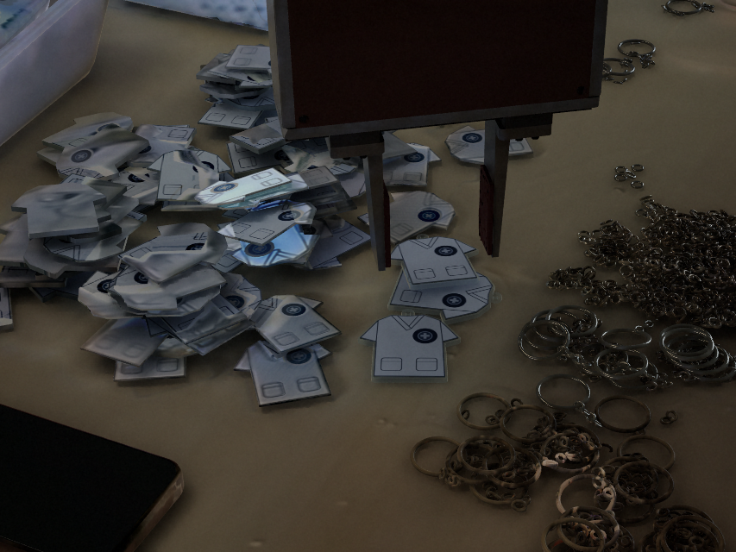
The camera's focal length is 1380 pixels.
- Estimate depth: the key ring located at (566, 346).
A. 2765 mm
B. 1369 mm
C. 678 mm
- C
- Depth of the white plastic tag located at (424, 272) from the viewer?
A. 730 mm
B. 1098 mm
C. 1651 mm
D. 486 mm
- A
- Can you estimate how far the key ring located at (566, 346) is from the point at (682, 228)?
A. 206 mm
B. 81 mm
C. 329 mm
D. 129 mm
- D
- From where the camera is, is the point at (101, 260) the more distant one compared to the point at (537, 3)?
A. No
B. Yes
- B
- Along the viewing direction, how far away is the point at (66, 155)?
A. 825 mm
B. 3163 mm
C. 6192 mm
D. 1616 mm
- A
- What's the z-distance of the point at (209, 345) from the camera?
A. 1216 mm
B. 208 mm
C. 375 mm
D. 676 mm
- D
